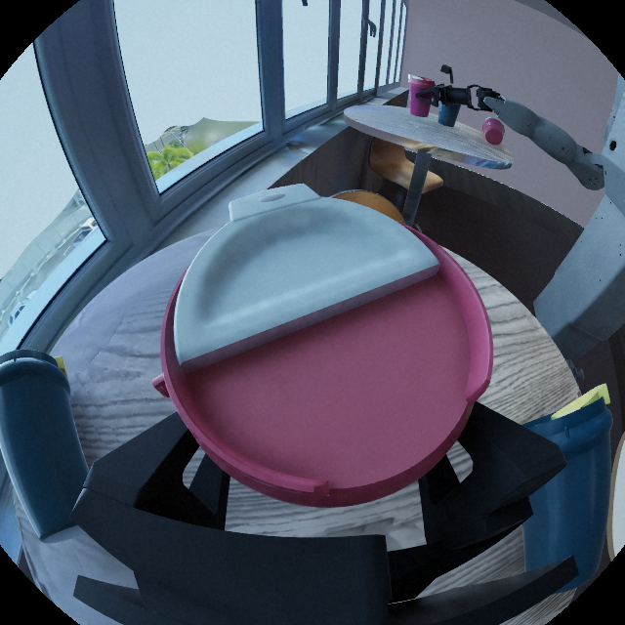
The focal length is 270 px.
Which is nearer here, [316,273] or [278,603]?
[278,603]

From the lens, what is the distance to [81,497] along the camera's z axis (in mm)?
35

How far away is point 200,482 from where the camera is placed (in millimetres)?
85

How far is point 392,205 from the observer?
0.651 m

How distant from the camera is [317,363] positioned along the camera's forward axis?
0.059 meters

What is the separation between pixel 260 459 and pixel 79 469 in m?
0.180

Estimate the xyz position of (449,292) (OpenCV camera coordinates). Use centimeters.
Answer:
(4.0, -0.6, 7.2)

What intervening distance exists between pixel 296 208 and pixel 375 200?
63.6 centimetres

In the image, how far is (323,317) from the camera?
0.065 m

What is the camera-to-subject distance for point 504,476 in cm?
4.4

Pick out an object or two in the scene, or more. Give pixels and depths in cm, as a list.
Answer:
- pink cup (421, 107): 62.6 cm

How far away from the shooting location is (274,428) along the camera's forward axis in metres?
0.050

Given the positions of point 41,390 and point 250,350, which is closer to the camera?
point 250,350

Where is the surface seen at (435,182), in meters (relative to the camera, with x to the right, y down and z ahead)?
(0.709, -0.754, 1.316)

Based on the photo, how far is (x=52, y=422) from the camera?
11.1cm

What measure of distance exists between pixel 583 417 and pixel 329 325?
16.6 cm

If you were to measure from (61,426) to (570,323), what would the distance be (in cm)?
82.3

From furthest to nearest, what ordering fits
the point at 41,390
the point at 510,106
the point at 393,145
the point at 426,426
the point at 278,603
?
the point at 393,145
the point at 510,106
the point at 41,390
the point at 426,426
the point at 278,603
